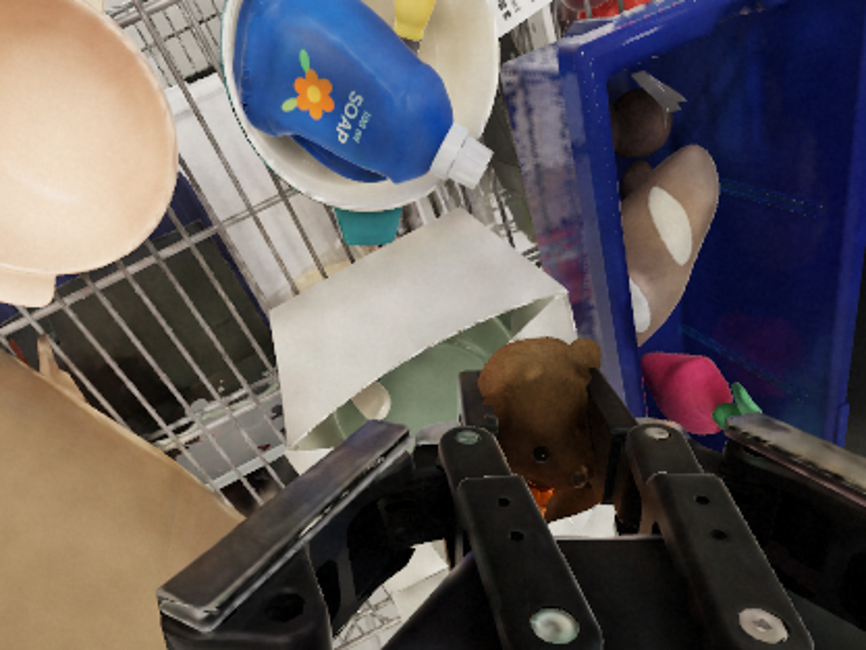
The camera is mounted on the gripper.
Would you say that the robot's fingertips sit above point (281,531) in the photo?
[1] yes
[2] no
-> 1
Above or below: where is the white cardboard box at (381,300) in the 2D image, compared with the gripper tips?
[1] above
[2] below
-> 1
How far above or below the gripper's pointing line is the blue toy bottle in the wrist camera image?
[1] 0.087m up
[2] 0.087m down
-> 1
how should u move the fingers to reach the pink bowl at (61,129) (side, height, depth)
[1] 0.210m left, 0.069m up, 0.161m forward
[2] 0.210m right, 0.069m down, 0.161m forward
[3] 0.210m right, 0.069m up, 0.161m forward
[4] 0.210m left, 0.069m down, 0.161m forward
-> 1
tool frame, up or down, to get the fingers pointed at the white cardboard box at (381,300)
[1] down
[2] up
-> 1
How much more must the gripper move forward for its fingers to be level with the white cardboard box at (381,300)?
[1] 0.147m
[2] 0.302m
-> 1
